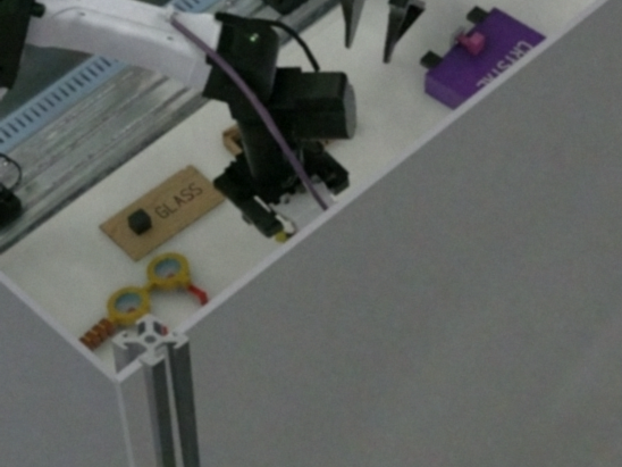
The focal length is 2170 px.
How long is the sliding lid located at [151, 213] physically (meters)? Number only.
0.13
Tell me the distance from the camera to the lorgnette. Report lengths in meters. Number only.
2.38
